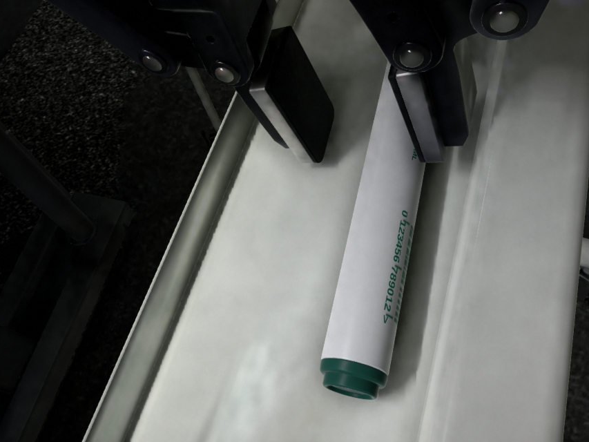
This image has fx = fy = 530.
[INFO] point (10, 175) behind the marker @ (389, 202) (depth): 0.495 m
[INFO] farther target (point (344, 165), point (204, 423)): point (344, 165)
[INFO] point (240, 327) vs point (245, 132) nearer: point (240, 327)
